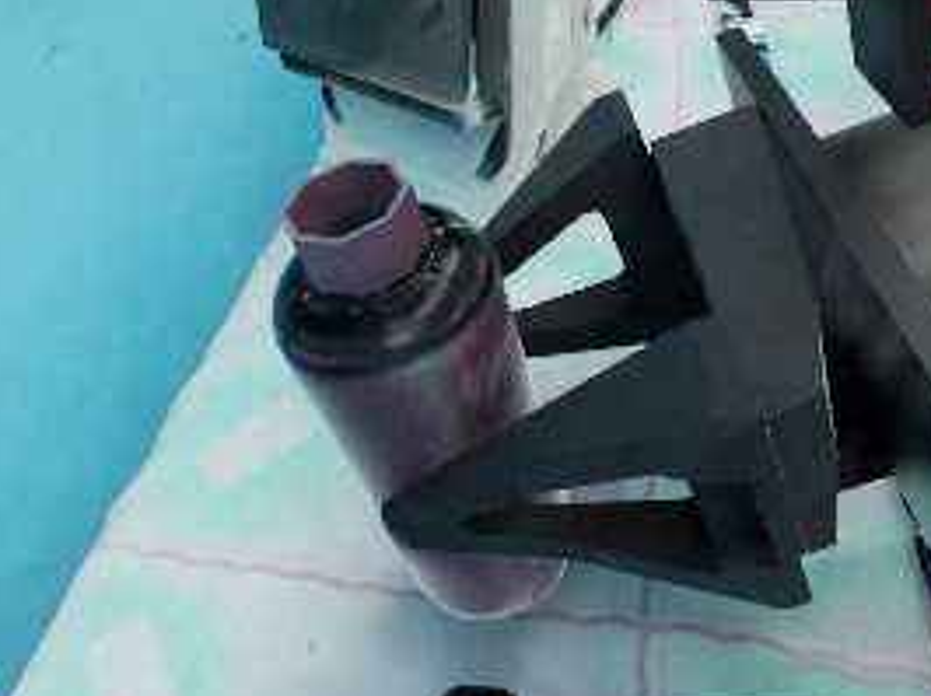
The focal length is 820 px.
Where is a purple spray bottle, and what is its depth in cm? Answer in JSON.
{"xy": [397, 274], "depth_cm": 13.9}
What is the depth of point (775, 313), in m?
0.127
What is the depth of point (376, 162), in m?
0.145
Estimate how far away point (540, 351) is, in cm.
20.2
